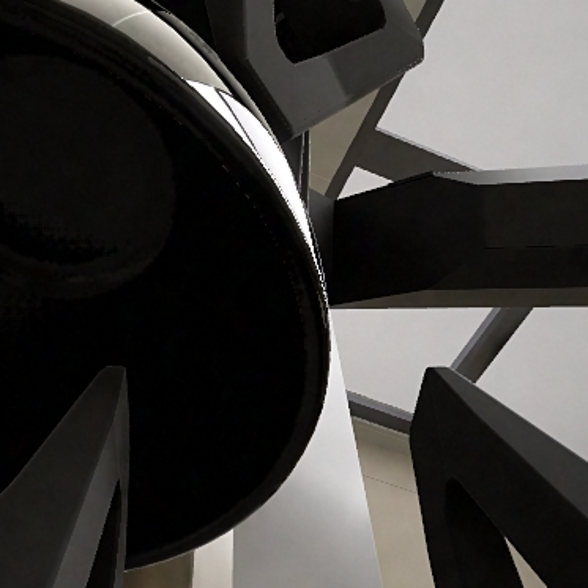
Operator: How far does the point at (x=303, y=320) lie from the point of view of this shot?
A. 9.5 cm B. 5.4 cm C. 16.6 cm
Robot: A. 9.5 cm
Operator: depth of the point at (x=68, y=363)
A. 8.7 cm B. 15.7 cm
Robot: B. 15.7 cm
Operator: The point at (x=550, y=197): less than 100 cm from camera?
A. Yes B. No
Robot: A. Yes
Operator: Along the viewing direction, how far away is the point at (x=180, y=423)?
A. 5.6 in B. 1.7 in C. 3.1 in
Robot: A. 5.6 in
